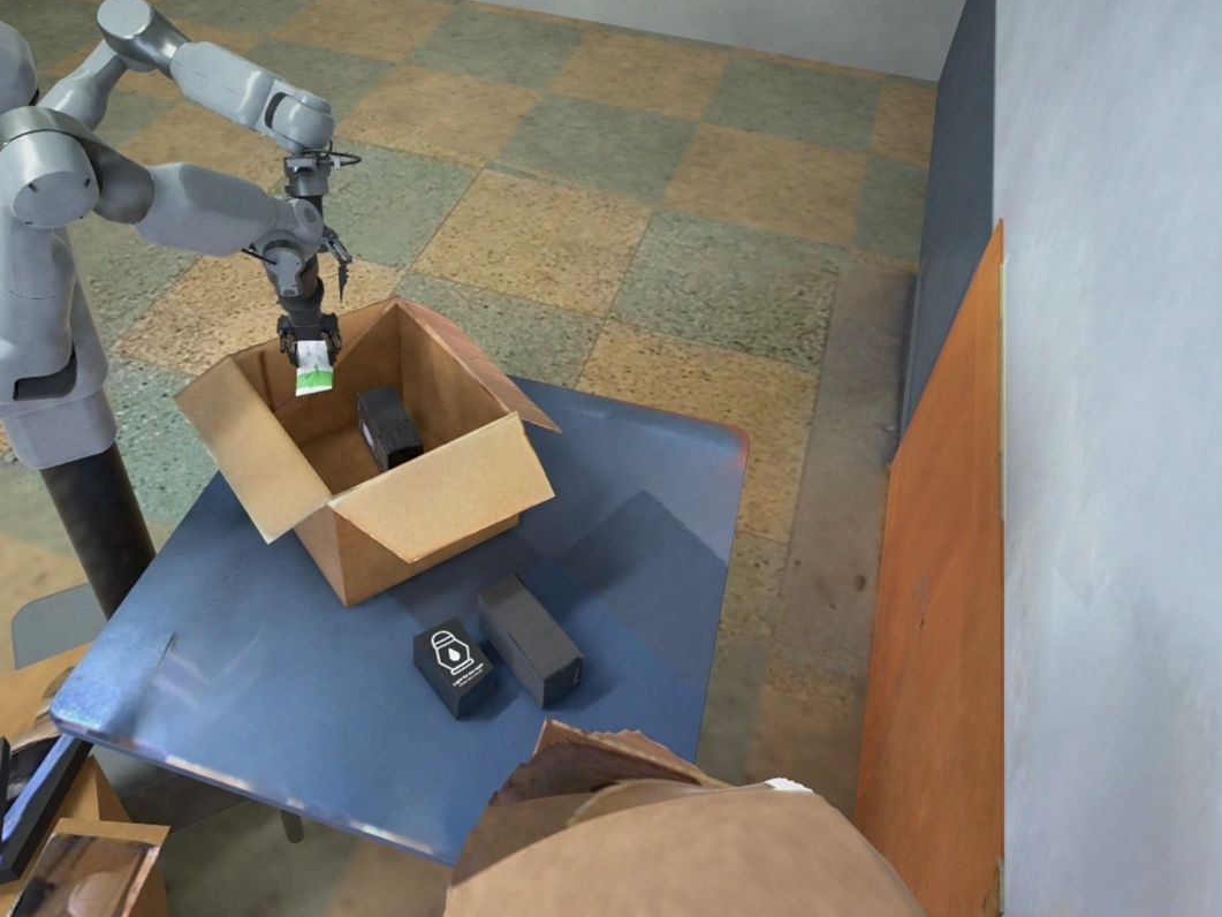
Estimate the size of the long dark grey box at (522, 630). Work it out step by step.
Actual size: about 20.5 cm
Endpoints: (489, 586), (569, 692)
Size in pixels = sqrt((569 - 489)^2 + (692 - 586)^2) = 133 px
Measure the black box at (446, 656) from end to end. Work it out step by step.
Actual size: about 13.9 cm
Endpoints: (427, 630), (481, 702)
Size in pixels = sqrt((481 - 427)^2 + (702 - 630)^2) = 90 px
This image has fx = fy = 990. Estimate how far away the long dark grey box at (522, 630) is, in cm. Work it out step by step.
Depth = focal length * actual size / size in pixels = 990 * 20.5 / 133 = 152.6 cm
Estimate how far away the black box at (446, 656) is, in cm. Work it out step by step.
Depth = focal length * actual size / size in pixels = 990 * 13.9 / 90 = 152.9 cm
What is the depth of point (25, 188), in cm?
99.8
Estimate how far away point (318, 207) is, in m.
1.583
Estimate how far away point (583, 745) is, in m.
1.031
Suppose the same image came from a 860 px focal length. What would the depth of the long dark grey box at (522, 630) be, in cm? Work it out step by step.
Depth = focal length * actual size / size in pixels = 860 * 20.5 / 133 = 132.6 cm
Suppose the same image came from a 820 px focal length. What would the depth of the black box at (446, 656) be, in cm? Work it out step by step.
Depth = focal length * actual size / size in pixels = 820 * 13.9 / 90 = 126.6 cm
